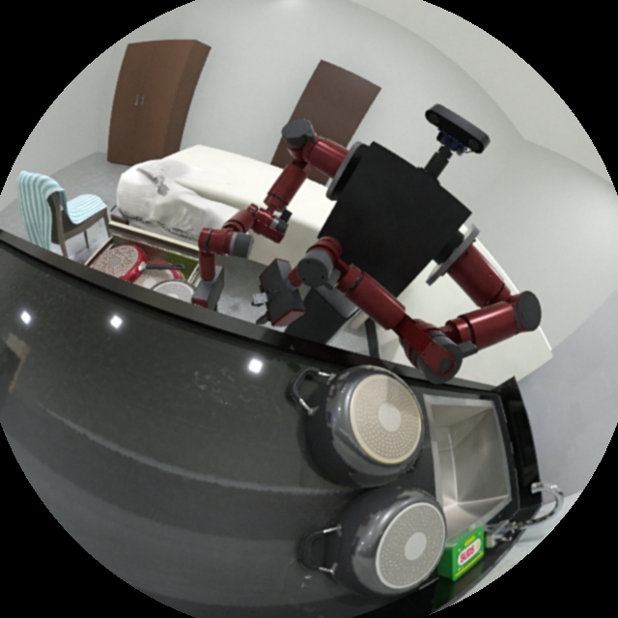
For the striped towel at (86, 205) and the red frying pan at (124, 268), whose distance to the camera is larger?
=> the striped towel
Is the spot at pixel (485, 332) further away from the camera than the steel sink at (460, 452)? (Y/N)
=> N
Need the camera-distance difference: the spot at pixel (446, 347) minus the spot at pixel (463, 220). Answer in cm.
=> -5.8 cm
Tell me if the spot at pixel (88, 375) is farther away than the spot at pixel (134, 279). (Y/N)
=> N
